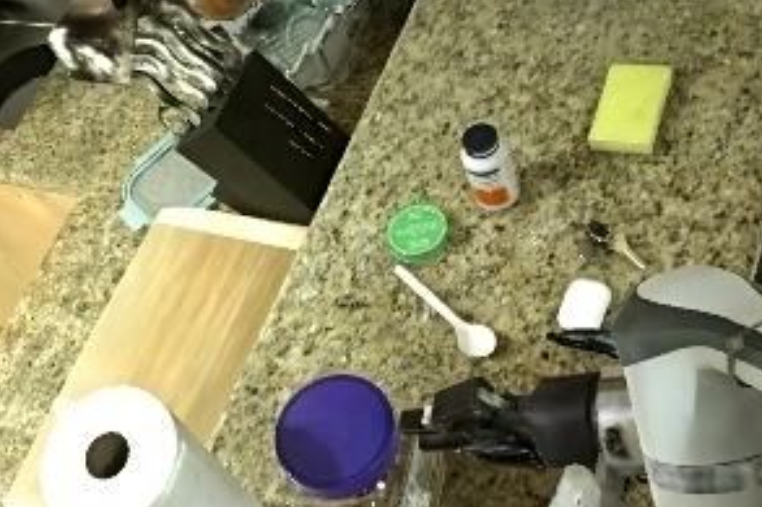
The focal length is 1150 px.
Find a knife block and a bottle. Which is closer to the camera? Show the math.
Knife block: pixel (256, 180), depth ≈ 147.4 cm
Bottle: pixel (492, 172), depth ≈ 125.9 cm
Comparison: 125.9 < 147.4
Answer: bottle
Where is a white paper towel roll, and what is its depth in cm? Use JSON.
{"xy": [92, 451], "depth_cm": 98.9}
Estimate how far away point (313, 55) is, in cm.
158.6
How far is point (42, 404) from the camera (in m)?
1.538
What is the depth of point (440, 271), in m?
1.300
